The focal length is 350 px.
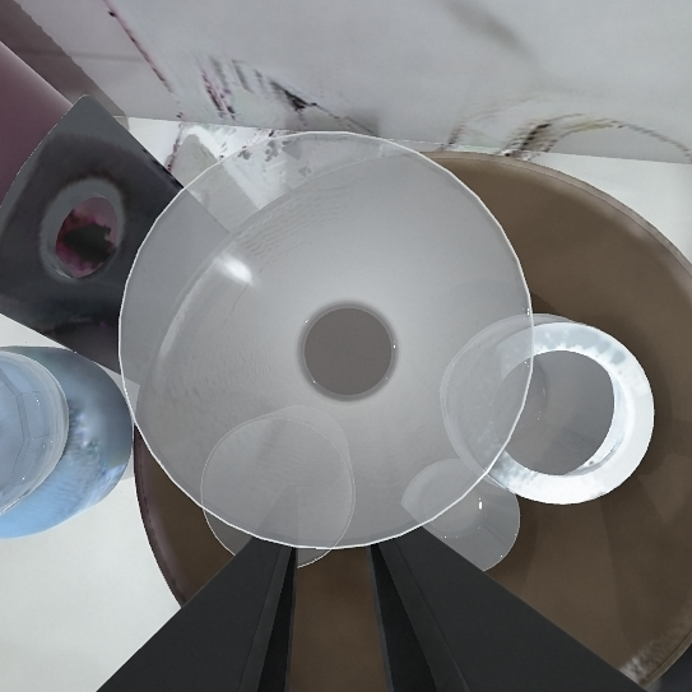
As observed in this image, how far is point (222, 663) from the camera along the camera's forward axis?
0.042 m

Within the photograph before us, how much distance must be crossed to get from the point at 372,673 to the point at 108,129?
0.197m

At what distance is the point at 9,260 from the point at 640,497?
0.736 ft

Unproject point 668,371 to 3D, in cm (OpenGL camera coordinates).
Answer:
(10.9, -0.9, -12.0)

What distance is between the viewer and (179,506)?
119 millimetres

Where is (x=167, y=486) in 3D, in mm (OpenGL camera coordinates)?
(-61, -48, -116)

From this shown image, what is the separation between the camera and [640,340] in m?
0.127

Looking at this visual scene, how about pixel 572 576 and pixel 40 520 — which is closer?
pixel 40 520

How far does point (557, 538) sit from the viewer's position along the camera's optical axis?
15.3cm

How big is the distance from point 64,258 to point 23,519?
0.327 feet

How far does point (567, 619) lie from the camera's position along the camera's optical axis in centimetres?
12.4

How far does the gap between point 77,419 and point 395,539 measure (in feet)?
0.331

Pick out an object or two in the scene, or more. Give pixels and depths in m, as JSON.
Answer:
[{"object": "clear tall cup", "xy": [365, 357], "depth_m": 0.178}, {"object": "white ring", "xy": [621, 464], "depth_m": 0.114}]

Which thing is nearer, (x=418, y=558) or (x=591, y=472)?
(x=418, y=558)

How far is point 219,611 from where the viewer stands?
2.00 inches

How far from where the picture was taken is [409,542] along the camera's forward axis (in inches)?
2.57

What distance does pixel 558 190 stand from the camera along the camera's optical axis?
0.351 feet

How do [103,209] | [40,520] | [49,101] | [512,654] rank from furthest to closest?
[103,209] > [49,101] > [40,520] > [512,654]
